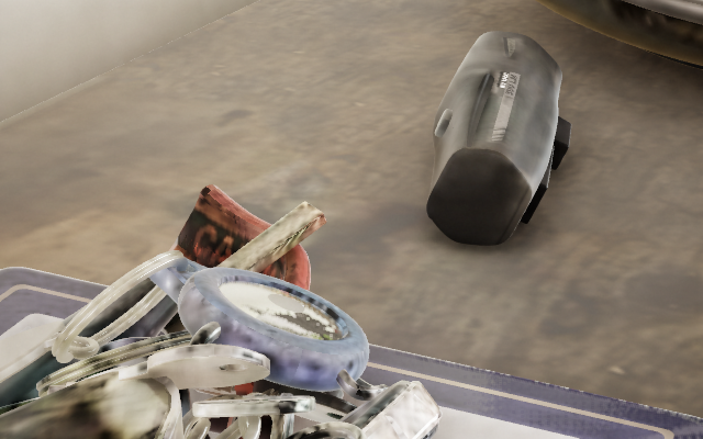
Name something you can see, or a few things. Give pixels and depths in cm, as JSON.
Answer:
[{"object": "round key tag", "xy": [305, 353], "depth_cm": 31.1}, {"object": "flat beige bar", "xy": [248, 256], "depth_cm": 36.8}]

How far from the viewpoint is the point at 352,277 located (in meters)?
0.467

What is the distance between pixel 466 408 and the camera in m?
0.354

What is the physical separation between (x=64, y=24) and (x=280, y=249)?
262mm

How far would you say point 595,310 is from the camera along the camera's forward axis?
45.5 centimetres

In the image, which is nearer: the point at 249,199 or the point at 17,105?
the point at 249,199

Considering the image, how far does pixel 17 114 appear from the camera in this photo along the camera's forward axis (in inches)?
22.46

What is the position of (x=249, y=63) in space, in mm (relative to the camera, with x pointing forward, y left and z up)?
(627, 36, 55)

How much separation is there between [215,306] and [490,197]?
0.179 metres

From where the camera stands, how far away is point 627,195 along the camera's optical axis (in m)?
0.527

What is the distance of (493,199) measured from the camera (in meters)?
0.481

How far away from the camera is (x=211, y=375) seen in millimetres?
298

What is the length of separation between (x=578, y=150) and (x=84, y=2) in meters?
0.180

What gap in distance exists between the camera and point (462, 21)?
2.243 ft

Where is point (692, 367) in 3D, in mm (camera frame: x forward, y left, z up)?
(428, -82, -36)

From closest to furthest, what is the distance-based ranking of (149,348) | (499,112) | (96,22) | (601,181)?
(149,348), (499,112), (601,181), (96,22)

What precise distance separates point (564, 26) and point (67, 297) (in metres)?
0.337

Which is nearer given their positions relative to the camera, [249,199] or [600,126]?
[249,199]
